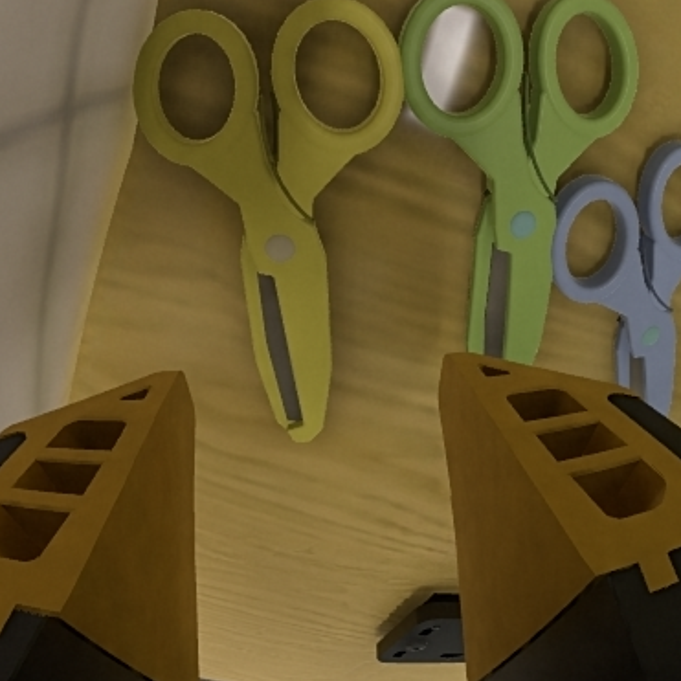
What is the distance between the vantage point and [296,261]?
12.5cm

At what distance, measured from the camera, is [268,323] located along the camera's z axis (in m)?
0.138

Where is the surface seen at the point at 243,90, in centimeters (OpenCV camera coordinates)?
(-2.1, -5.5, 10.0)

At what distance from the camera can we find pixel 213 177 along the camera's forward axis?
4.37 inches

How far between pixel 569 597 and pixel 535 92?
108mm

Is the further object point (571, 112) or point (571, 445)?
point (571, 112)

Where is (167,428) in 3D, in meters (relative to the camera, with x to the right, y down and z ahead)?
(-0.029, 0.015, 0.081)

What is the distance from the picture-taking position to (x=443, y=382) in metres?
0.100

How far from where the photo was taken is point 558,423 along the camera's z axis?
6.6cm

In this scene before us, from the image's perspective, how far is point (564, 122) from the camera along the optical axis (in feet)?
0.347

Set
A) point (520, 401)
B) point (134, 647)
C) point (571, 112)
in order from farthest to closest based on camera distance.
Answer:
point (571, 112) > point (520, 401) > point (134, 647)

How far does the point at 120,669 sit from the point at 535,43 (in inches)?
5.50

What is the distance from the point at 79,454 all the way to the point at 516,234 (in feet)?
0.359

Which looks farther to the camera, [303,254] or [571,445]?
[303,254]

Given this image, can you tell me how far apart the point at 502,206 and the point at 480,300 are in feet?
0.096

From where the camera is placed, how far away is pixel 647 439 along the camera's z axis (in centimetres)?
5.9

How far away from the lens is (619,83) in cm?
10.2
